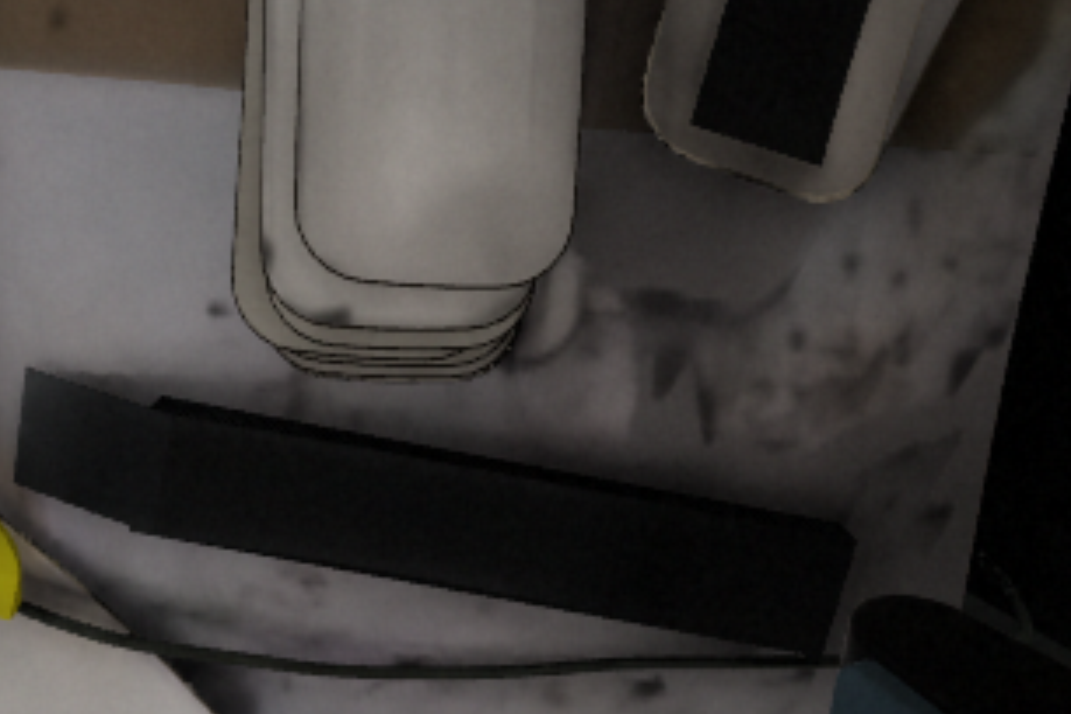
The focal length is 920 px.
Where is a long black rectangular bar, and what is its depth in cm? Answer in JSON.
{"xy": [250, 491], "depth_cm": 28.6}
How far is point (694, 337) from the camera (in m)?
0.30
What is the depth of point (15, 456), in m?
0.31
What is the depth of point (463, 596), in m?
0.32
